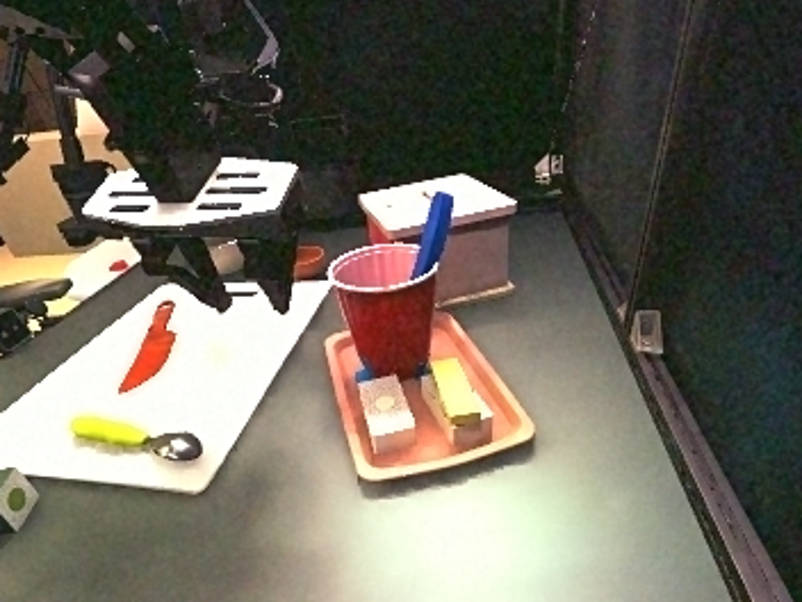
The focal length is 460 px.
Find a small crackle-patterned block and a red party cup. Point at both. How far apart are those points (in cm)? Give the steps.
Small crackle-patterned block: pixel (383, 395), depth ≈ 40.2 cm
Red party cup: pixel (388, 322), depth ≈ 39.1 cm
Difference in the image plane ≈ 6.3 cm
Depth difference = 40.2 - 39.1 = 1.1 cm
Straight-line distance = √(difference in the image plane² + depth difference²) = √(6.3² + 1.1²) = 6.4 cm
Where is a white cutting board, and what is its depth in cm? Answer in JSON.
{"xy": [30, 438], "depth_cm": 44.0}
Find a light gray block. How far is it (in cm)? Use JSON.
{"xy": [456, 432], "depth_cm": 36.3}
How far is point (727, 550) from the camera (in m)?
0.263
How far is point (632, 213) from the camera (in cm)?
50.2
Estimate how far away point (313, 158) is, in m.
0.846
